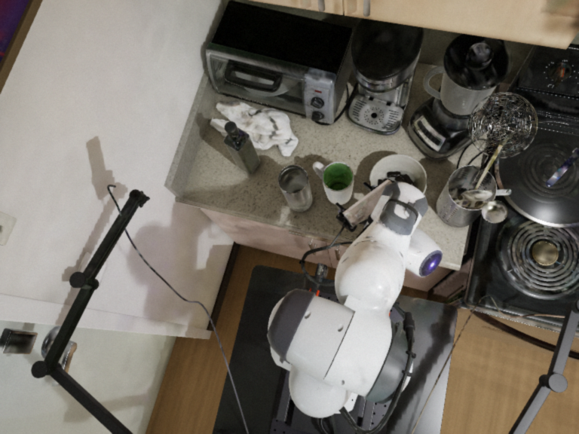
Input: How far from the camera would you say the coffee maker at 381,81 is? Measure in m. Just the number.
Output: 1.22
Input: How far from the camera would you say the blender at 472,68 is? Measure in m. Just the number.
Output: 1.16
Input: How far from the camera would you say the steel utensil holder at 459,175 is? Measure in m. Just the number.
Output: 1.33
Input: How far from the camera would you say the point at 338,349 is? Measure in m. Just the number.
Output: 0.69
